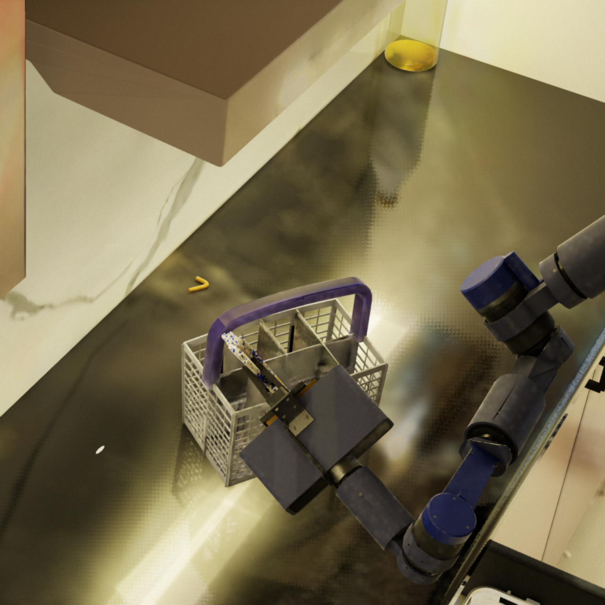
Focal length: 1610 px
Between the grey cutlery basket at (227, 400) and the point at (266, 64), the object deeper in the scene is the grey cutlery basket at (227, 400).
Along the optical axis, the point at (488, 592) is offset behind the point at (319, 404) by 1.0 ft.
Checking the point at (248, 53) against the point at (583, 253), the farther from the camera turns out to be the point at (583, 253).
Looking through the camera, the point at (116, 49) is about 3.7 ft away.
The point at (215, 90) has a depth from the camera of 3.6 ft.
